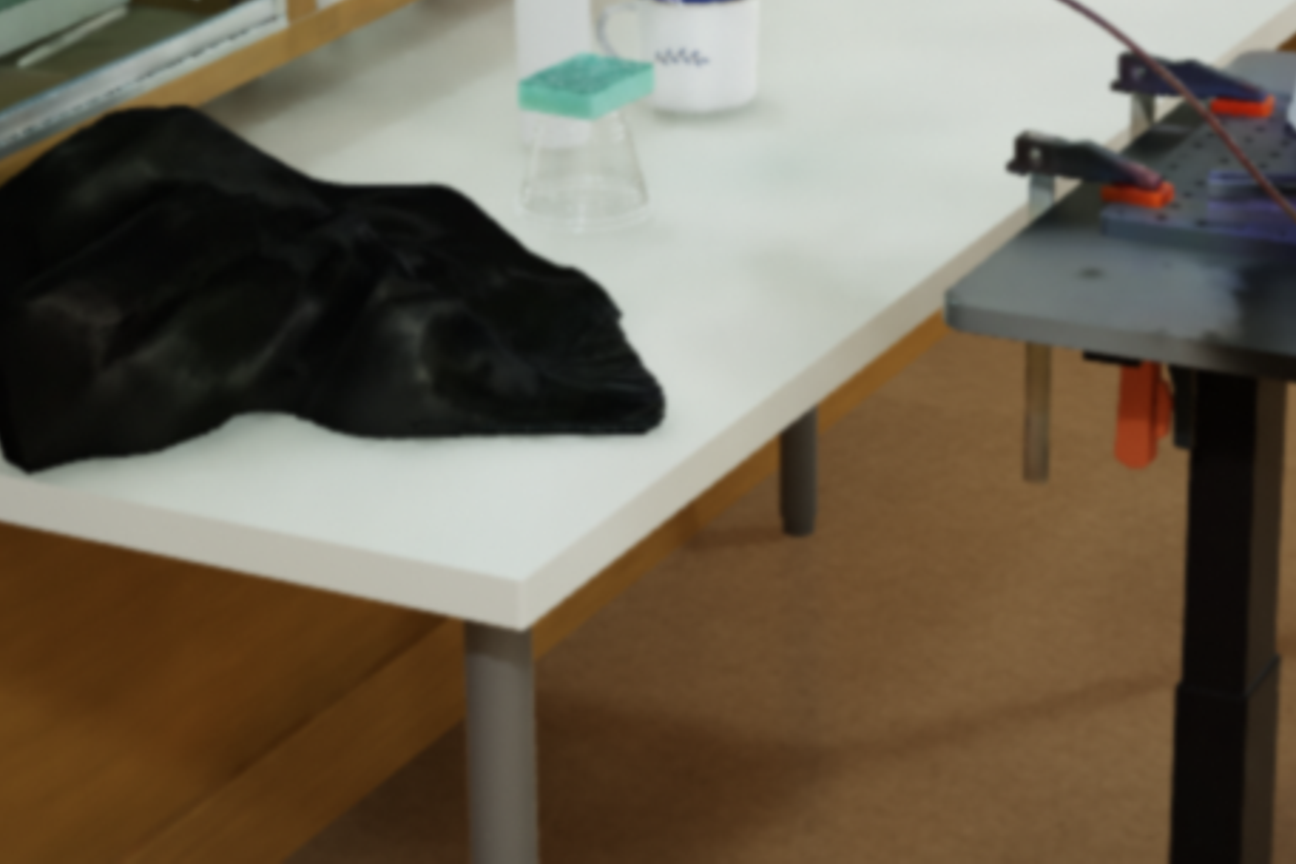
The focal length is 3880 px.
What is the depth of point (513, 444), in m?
2.266
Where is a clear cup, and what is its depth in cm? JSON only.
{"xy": [581, 166], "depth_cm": 262.4}
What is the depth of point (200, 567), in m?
3.268
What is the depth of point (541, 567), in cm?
210.1
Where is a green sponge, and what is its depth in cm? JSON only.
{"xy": [598, 86], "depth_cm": 260.4}
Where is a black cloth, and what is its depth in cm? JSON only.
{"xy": [200, 251], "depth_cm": 229.1}
